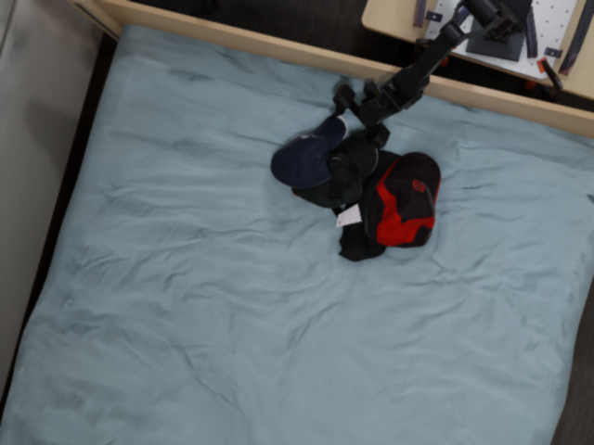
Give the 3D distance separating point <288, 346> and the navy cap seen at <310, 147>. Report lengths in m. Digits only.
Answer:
0.56
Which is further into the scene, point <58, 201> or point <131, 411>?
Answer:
point <58, 201>
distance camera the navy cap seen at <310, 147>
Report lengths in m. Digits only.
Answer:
1.76
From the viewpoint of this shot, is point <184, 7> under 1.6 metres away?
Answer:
No
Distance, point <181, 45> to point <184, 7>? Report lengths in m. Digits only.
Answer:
0.95
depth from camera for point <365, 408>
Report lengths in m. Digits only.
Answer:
1.88
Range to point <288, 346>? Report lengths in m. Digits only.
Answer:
1.91
